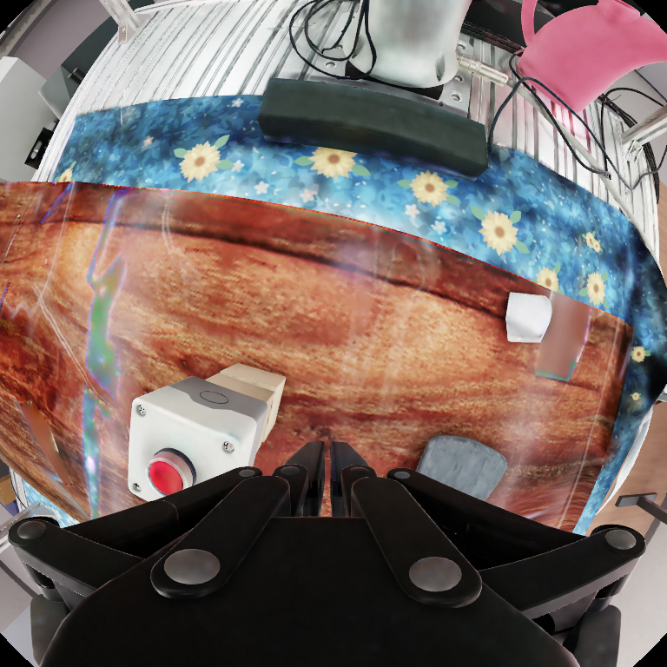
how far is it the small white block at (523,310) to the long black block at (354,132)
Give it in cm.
Roughly 28.9 centimetres in a straight line.
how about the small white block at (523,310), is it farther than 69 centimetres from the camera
No.
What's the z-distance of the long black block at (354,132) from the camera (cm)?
It's roughly 29.1 centimetres from the lens.
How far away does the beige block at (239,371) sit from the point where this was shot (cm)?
About 31.3 centimetres.
